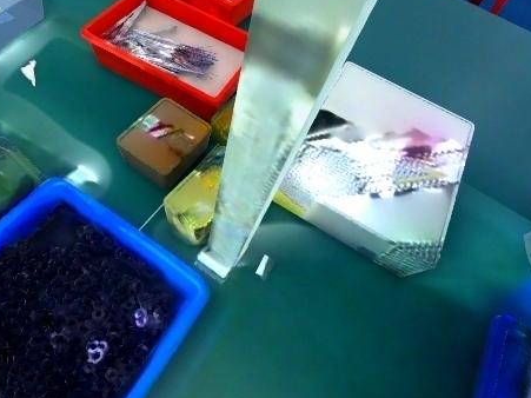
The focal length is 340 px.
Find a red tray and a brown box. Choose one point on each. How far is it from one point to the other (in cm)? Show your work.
Red tray: pixel (181, 95), depth ≈ 45.4 cm
Brown box: pixel (166, 153), depth ≈ 38.8 cm
Offset in the image plane ≈ 8.2 cm
Depth offset = 45.4 - 38.8 = 6.6 cm
Total distance = √(offset in the image plane² + depth offset²) = √(8.2² + 6.6²) = 10.5 cm
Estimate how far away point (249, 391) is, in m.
0.322
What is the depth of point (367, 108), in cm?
44.4
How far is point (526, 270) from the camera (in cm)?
42.3
